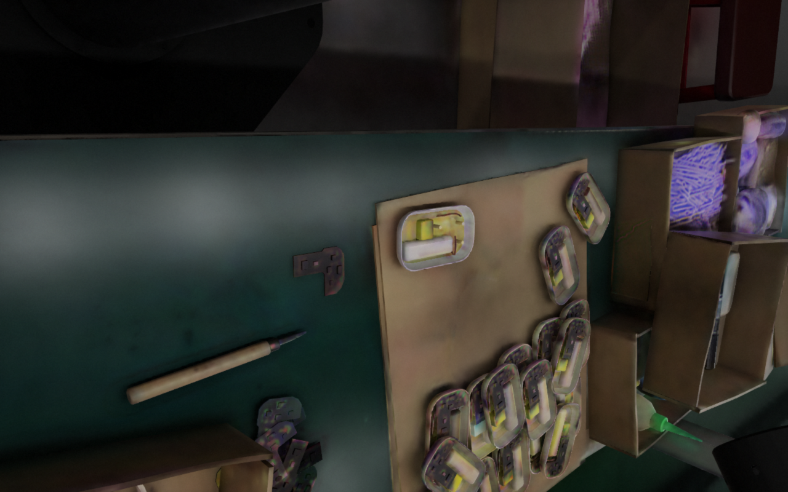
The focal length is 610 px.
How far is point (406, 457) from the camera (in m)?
0.558
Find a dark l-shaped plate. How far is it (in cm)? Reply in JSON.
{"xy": [303, 263], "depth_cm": 45.1}
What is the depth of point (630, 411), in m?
0.719
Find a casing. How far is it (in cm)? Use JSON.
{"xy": [559, 280], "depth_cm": 65.2}
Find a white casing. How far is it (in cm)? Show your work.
Location: (433, 230)
Endpoints: (432, 208), (439, 266)
Size in the image = sqrt((439 - 432)**2 + (266 - 208)**2) = 58 px
Actual size ~ 5.1 cm
Distance = focal length * actual size / size in the image = 610 * 5.1 / 58 = 53.6 cm
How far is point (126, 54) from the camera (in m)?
0.657
